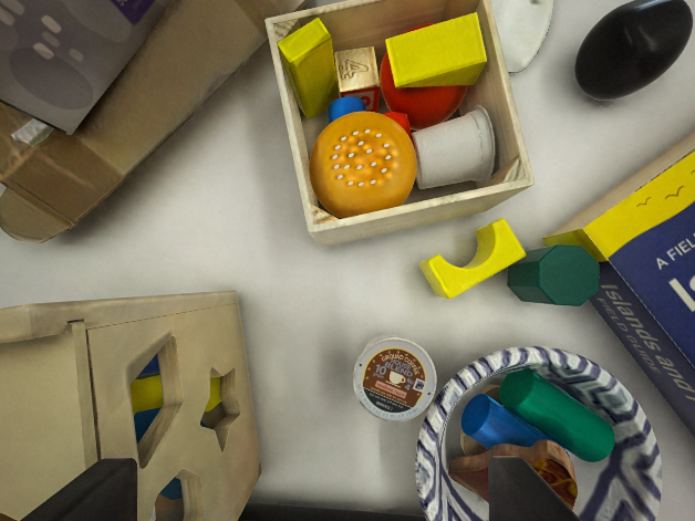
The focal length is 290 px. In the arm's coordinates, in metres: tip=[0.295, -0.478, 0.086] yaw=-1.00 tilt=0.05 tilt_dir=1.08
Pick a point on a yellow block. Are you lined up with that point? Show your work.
Yellow block: at (491, 247)
Where the gripper would land: (346, 341)
Gap right in the picture ≈ 0.099 m
Gap up in the picture ≈ 0.069 m
Picture right, in the arm's axes = (cos(yaw), sin(yaw)) = (cos(-1.00), sin(-1.00)) = (0.540, -0.841)
Picture up, in the arm's axes = (-sin(yaw), cos(yaw)) = (0.841, 0.540)
Move = gap right × picture right + gap up × picture up = 0.099 × (0.540, -0.841) + 0.069 × (0.841, 0.540) = (0.111, -0.046) m
Goal = tip + move = (0.295, -0.478) + (0.111, -0.046) = (0.406, -0.524) m
Length of the move = √(0.111² + (-0.046)²) = 0.120 m
Lined up (within 0.02 m)? 0.120 ≥ 0.02, so no
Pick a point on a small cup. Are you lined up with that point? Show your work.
Small cup: at (393, 389)
Where the gripper would land: (346, 341)
Gap right in the picture ≈ 0.030 m
Gap up in the picture ≈ -0.019 m
Picture right, in the arm's axes = (cos(yaw), sin(yaw)) = (cos(-1.00), sin(-1.00)) = (0.540, -0.841)
Picture up, in the arm's axes = (-sin(yaw), cos(yaw)) = (0.841, 0.540)
Move = gap right × picture right + gap up × picture up = 0.030 × (0.540, -0.841) + (-0.019) × (0.841, 0.540) = (0.000, -0.035) m
Goal = tip + move = (0.295, -0.478) + (0.000, -0.035) = (0.295, -0.513) m
Length of the move = √(0.000² + (-0.035)²) = 0.035 m
Lined up (within 0.02 m)? 0.035 ≥ 0.02, so no
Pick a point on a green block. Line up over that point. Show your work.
Green block: at (537, 398)
Where the gripper would land: (346, 341)
Gap right in the picture ≈ 0.120 m
Gap up in the picture ≈ -0.026 m
Picture right, in the arm's axes = (cos(yaw), sin(yaw)) = (cos(-1.00), sin(-1.00)) = (0.540, -0.841)
Picture up, in the arm's axes = (-sin(yaw), cos(yaw)) = (0.841, 0.540)
Move = gap right × picture right + gap up × picture up = 0.120 × (0.540, -0.841) + (-0.026) × (0.841, 0.540) = (0.043, -0.115) m
Goal = tip + move = (0.295, -0.478) + (0.043, -0.115) = (0.338, -0.593) m
Length of the move = √(0.043² + (-0.115)²) = 0.123 m
Lined up before moving (within 0.02 m)? 0.123 ≥ 0.02, so no
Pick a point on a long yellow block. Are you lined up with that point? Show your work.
Long yellow block: at (435, 65)
Where the gripper would land: (346, 341)
Gap right in the picture ≈ 0.054 m
Gap up in the picture ≈ 0.173 m
Picture right, in the arm's axes = (cos(yaw), sin(yaw)) = (cos(-1.00), sin(-1.00)) = (0.540, -0.841)
Picture up, in the arm's axes = (-sin(yaw), cos(yaw)) = (0.841, 0.540)
Move = gap right × picture right + gap up × picture up = 0.054 × (0.540, -0.841) + 0.173 × (0.841, 0.540) = (0.175, 0.048) m
Goal = tip + move = (0.295, -0.478) + (0.175, 0.048) = (0.470, -0.430) m
Length of the move = √(0.175² + 0.048²) = 0.181 m
Lined up (within 0.02 m)? 0.181 ≥ 0.02, so no
